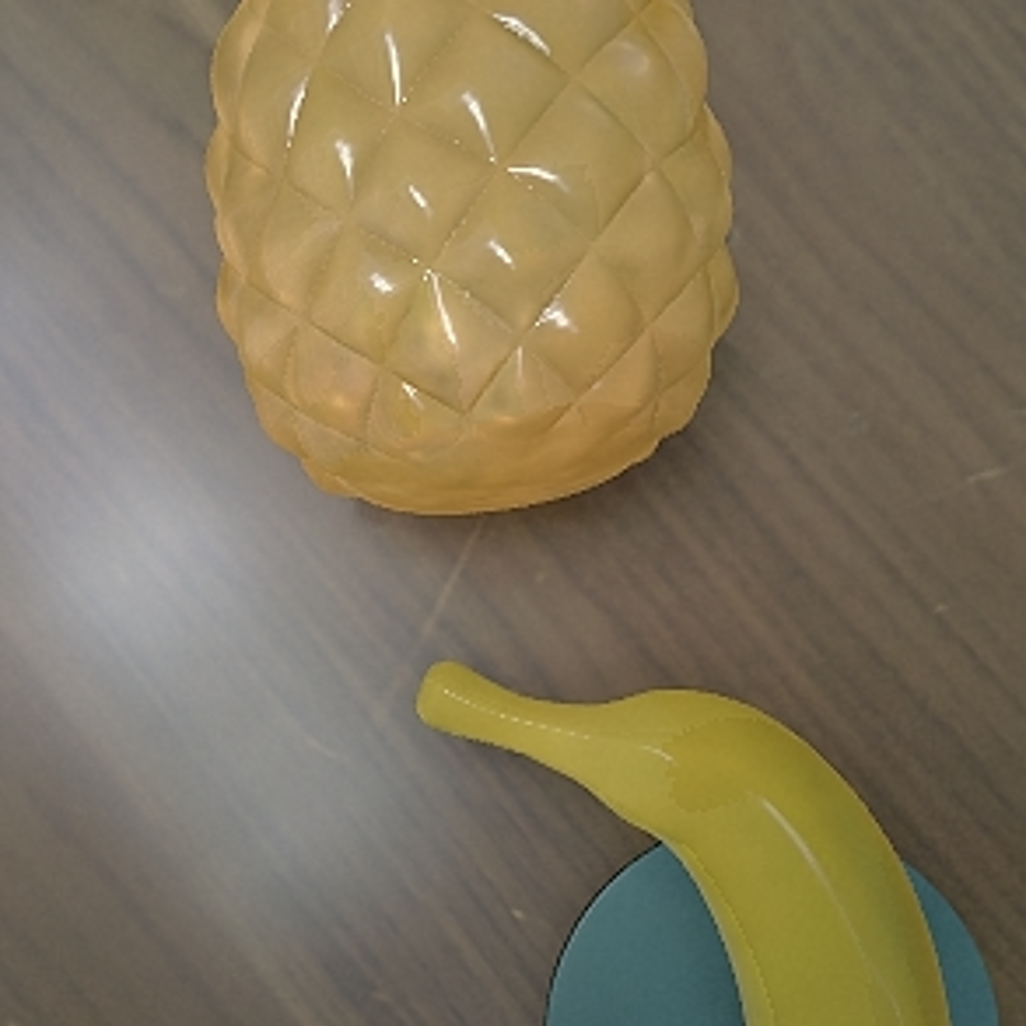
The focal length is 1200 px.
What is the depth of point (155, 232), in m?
0.25
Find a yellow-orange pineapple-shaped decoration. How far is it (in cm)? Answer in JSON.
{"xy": [393, 222], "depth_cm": 16.2}
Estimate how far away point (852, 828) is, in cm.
20.5
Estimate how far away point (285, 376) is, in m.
0.18
